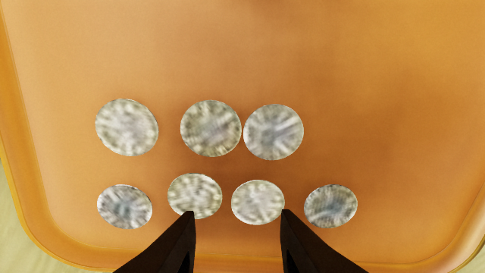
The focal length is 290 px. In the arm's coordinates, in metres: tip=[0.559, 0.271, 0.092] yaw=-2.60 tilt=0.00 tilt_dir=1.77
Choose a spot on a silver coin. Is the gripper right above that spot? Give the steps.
Silver coin: pixel (286, 130)
Where the gripper would land: (237, 190)
Offset right in the picture ~ 0.020 m
Offset up in the picture ~ 0.030 m
Picture right, in the arm's axes = (cos(yaw), sin(yaw)) = (cos(-2.60), sin(-2.60)) = (-0.857, -0.516)
Picture up, in the arm's axes = (-sin(yaw), cos(yaw)) = (0.516, -0.857)
Move = offset right * picture right + offset up * picture up = 0.020 * (-0.857, -0.516) + 0.030 * (0.516, -0.857) = (-0.002, -0.036) m
Target = tip + move = (0.559, 0.271) + (-0.002, -0.036) = (0.557, 0.235) m
Length of the move = sqrt((-0.002)**2 + (-0.036)**2) = 0.036 m
Lined up (within 0.02 m)? 0.036 >= 0.02, so no
